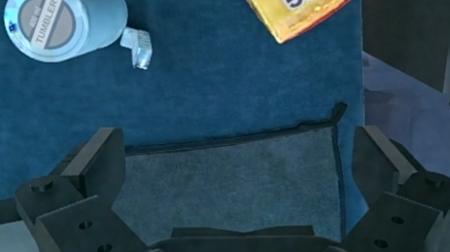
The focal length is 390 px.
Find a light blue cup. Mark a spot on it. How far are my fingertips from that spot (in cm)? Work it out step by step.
Where the fingertips would meet: pixel (239, 143), depth ~ 15.3 cm
Light blue cup: pixel (47, 4), depth ~ 31.7 cm
Ahead = object depth - fingertip depth = 31.7 - 15.3 = 16.4 cm
Right of the fingertips ~ -15.9 cm
Down from the fingertips ~ -8.4 cm
Straight-line distance = sqrt(ahead**2 + right**2 + down**2) = sqrt(16.4**2 + (-15.9)**2 + (-8.4)**2) = 24.3 cm
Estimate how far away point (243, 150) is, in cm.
46.4
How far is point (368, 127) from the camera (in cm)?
14.2
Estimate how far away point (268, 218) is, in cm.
48.9
